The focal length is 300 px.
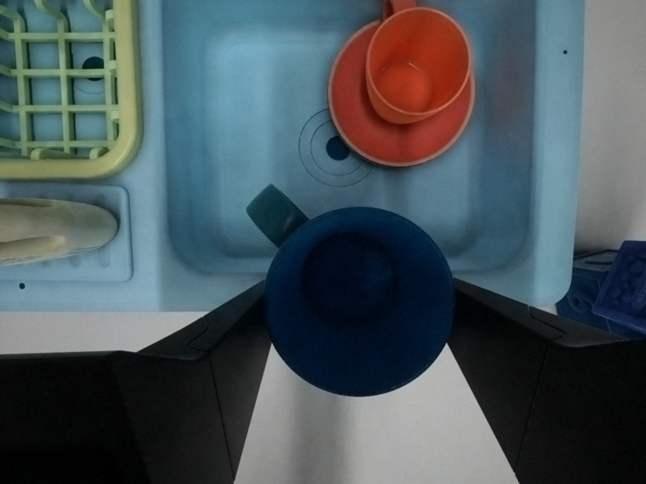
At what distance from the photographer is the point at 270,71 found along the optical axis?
0.215 metres

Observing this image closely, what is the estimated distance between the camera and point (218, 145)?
0.710 ft

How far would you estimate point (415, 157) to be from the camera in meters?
0.208

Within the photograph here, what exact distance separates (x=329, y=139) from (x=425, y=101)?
0.228ft

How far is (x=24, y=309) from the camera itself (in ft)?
0.549

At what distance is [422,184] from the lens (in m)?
0.218

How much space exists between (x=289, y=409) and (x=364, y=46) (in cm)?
29.5

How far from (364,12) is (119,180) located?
18.3cm

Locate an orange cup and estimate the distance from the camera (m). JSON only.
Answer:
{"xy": [400, 81], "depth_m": 0.205}

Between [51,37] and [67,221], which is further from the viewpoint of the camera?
[51,37]

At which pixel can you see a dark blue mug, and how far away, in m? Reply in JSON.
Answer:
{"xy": [388, 299], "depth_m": 0.129}

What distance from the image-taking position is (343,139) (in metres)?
0.206

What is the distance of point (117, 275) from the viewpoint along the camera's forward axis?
0.162 metres

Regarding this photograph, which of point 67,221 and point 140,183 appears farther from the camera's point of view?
point 140,183

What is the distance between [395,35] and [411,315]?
167 mm

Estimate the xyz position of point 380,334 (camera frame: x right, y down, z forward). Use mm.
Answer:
(23, 37, 119)

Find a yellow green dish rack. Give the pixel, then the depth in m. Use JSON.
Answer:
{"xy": [128, 47], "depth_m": 0.151}

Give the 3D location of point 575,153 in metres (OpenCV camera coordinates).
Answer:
(0.134, -0.047, 0.160)

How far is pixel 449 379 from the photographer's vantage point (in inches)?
10.51

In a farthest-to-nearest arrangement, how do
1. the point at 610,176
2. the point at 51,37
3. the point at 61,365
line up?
the point at 610,176, the point at 51,37, the point at 61,365
